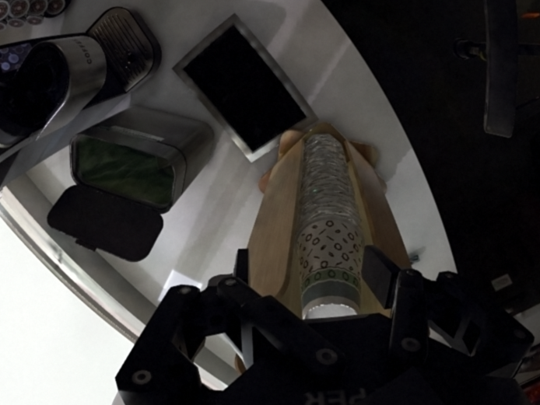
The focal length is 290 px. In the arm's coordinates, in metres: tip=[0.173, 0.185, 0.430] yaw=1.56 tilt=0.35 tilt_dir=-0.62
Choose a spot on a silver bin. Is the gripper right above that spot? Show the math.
Silver bin: at (131, 207)
Where the gripper would land: (311, 104)
Error right in the picture ≈ -0.318 m
Error up in the picture ≈ -0.144 m
Picture right, in the arm's axes = (cos(yaw), sin(yaw)) = (cos(1.56), sin(1.56)) = (0.011, 1.000)
Picture up, in the arm's axes = (-sin(yaw), cos(yaw)) = (-1.000, 0.011)
Move = error right × picture right + error up × picture up = -0.318 × (0.011, 1.000) + (-0.144) × (-1.000, 0.011) = (0.141, -0.320) m
New position = tip + move = (0.173, 0.185) + (0.141, -0.320) = (0.314, -0.135) m
Length of the move = √(0.141² + (-0.320)²) = 0.350 m
Lined up (within 0.02 m)? 0.350 ≥ 0.02, so no
